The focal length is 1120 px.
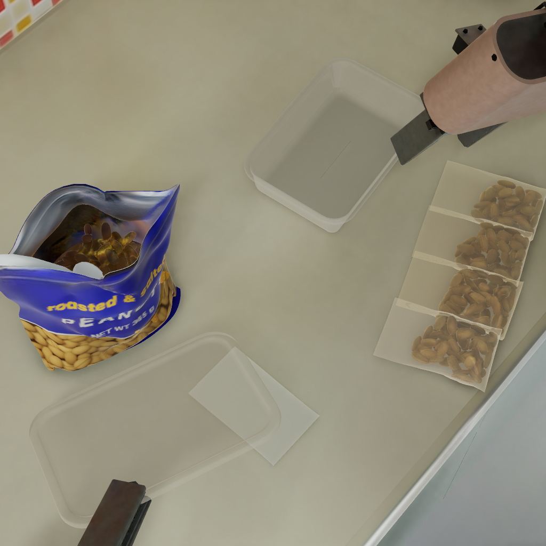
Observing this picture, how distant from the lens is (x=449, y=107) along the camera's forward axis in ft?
2.714

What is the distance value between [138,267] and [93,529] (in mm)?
199

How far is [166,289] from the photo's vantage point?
97.3 centimetres

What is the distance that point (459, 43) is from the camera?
2.925ft

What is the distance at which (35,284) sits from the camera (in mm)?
838

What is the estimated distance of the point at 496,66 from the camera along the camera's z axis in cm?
77.3

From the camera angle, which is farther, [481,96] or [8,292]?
[8,292]

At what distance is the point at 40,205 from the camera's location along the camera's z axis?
83.9 centimetres

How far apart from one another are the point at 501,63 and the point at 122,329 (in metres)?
0.361

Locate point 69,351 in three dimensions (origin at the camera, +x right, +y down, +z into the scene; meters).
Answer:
(-0.169, 0.066, 0.933)

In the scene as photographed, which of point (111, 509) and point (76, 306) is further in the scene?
point (76, 306)

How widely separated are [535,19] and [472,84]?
63 millimetres

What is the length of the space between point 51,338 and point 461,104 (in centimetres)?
38.2

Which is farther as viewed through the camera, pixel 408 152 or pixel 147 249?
pixel 408 152

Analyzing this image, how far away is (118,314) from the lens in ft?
2.886

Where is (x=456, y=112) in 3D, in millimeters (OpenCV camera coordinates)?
(135, -118, 826)

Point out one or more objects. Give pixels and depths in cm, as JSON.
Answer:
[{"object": "clear plastic container lid", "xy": [70, 438], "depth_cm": 82.5}]

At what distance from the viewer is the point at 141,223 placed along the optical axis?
93.7 cm
